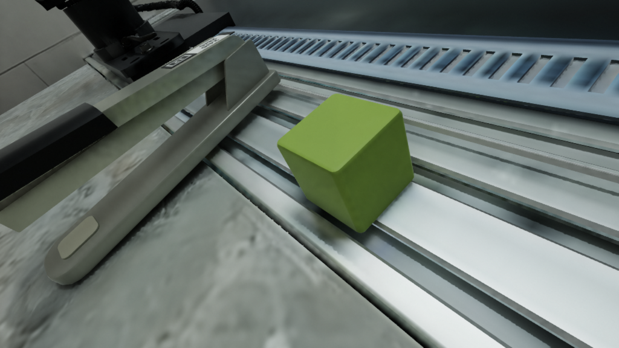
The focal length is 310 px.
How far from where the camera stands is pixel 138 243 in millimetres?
142

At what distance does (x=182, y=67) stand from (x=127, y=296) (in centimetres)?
10.4

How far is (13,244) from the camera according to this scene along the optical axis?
18.4 cm

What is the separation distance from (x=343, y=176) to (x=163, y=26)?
1.527 feet

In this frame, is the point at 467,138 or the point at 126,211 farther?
the point at 126,211

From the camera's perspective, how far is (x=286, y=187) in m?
0.138

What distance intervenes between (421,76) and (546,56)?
0.048 metres

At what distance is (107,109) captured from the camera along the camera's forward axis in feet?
0.432

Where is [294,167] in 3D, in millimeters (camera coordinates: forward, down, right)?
(100, -2, -5)

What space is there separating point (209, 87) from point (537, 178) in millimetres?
149

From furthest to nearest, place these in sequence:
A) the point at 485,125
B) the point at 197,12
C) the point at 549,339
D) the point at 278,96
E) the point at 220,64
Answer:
the point at 197,12
the point at 278,96
the point at 220,64
the point at 485,125
the point at 549,339

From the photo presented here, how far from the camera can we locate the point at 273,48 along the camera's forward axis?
24.8cm

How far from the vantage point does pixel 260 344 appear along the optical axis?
0.293ft

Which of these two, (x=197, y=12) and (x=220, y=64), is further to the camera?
(x=197, y=12)

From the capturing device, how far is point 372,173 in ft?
0.293

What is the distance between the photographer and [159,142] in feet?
0.691

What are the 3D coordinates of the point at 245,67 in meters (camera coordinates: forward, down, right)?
(0.171, -0.059, -0.036)
